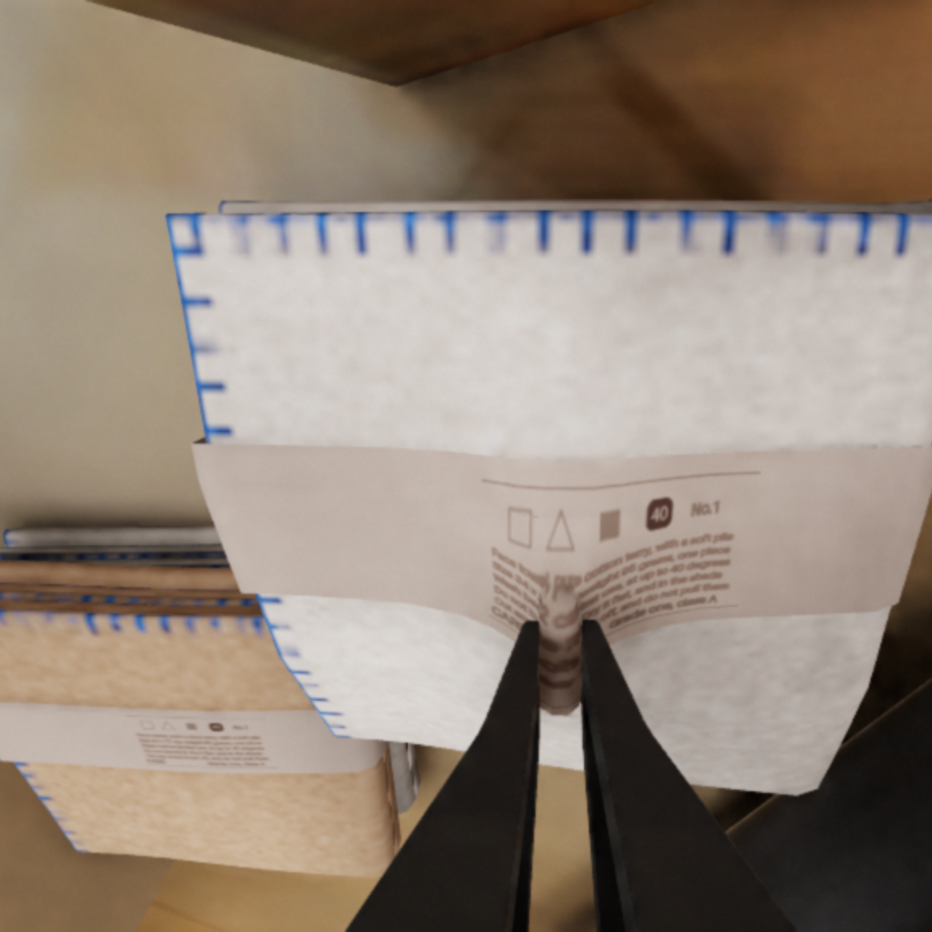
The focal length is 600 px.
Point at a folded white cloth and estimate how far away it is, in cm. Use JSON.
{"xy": [366, 458], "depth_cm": 13.5}
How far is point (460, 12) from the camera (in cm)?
12.2
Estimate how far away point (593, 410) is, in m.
0.13
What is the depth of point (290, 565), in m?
0.15
